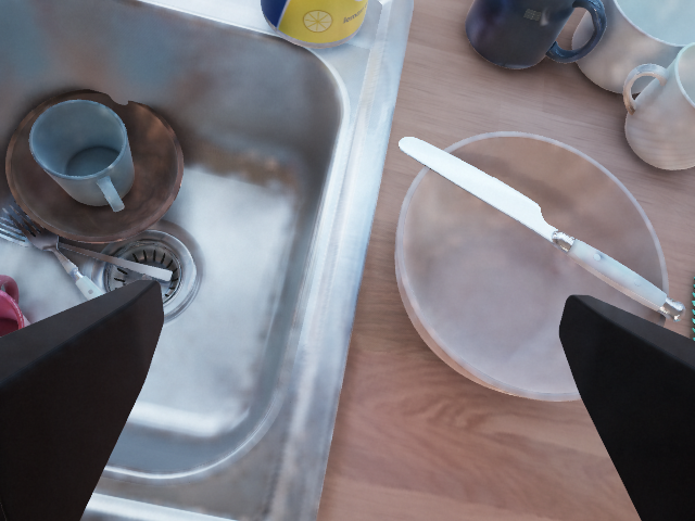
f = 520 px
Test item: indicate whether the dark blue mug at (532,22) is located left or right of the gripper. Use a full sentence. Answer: With the gripper as reference, the dark blue mug at (532,22) sits to the right.
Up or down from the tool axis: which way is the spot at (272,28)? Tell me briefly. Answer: Move the gripper up.
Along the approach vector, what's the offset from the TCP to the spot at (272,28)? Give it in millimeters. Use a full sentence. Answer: Ignoring sideways offset, the spot at (272,28) is ahead of the fingertips along the gripper's pointing direction by 438mm.
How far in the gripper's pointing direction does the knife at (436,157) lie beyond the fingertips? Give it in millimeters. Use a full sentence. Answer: The forward offset of the knife at (436,157) from the gripper's fingertips along the gripper's axis is 264mm.
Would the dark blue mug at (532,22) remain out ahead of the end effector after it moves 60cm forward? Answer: No
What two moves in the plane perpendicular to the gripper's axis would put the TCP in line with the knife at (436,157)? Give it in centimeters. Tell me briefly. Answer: Go 6.2cm right and 3.2cm down.
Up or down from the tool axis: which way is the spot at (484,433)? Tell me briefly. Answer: Move the gripper down.
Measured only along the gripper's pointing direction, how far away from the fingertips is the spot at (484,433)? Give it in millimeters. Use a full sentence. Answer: Projected onto the approach axis, the distance from the fingertips to the spot at (484,433) comes to 201mm.
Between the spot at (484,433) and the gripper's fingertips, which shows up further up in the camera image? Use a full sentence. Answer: The gripper's fingertips are further up in the camera image.
